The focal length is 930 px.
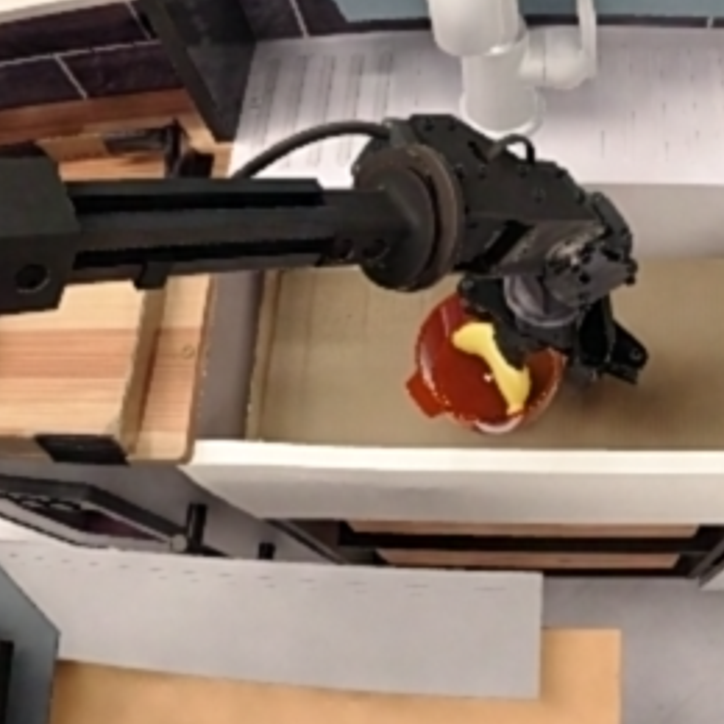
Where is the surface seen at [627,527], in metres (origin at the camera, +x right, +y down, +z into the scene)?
(0.211, 0.133, 0.708)

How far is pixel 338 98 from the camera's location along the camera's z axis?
1.789 ft

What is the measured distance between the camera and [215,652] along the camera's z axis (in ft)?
1.427

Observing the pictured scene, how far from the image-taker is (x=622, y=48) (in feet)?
1.701

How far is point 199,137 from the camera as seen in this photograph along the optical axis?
1.826 ft

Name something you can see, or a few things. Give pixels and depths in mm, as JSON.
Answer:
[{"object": "tap lever", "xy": [572, 65], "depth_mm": 452}]

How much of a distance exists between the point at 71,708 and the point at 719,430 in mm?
402

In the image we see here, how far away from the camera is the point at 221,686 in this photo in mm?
448

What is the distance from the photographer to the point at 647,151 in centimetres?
49.0

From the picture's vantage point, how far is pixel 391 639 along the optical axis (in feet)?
1.377

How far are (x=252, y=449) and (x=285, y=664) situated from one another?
117 millimetres

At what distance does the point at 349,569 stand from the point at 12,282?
0.262m

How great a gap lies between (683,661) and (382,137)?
0.747 m

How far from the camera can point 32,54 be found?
54.7cm

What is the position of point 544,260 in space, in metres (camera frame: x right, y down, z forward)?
(0.069, -0.039, 0.344)
